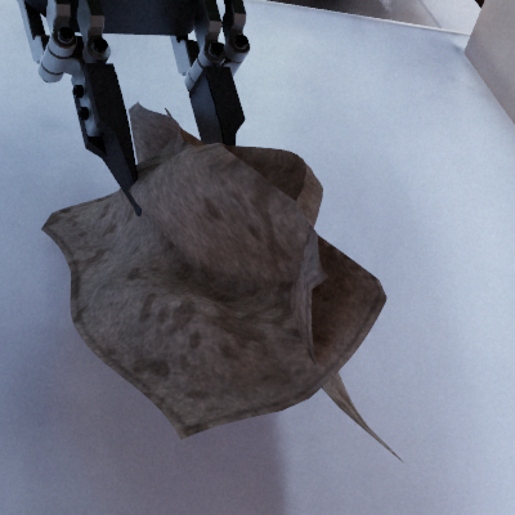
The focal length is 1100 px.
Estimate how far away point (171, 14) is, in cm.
45.4
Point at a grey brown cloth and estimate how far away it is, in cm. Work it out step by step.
Pixel: (206, 252)
Edges: (150, 401), (317, 234)
Apparent size = √((317 − 150)² + (401 − 234)²) = 236 px
Real size ≈ 7.1 cm
Depth = focal length × real size ÷ apparent size = 1100 × 7.1 ÷ 236 = 33.1 cm
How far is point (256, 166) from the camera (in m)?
0.377
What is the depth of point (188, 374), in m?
0.327
